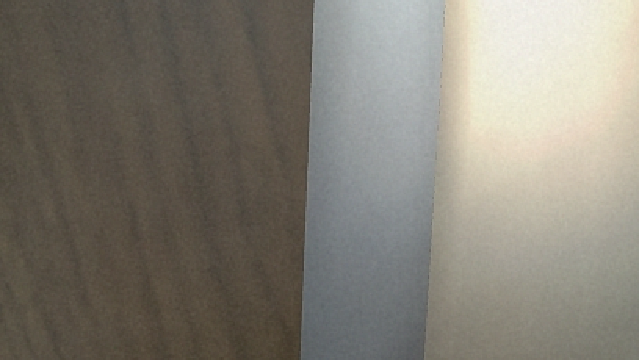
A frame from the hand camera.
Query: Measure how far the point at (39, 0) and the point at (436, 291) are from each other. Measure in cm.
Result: 15.6 cm.
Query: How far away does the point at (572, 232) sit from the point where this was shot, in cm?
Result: 5.8 cm.
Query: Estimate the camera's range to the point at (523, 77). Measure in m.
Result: 0.056 m.
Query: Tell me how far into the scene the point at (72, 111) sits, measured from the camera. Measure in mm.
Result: 211 mm.
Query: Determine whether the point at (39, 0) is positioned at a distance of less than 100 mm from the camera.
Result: No.
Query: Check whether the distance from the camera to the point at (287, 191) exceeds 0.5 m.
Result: No.
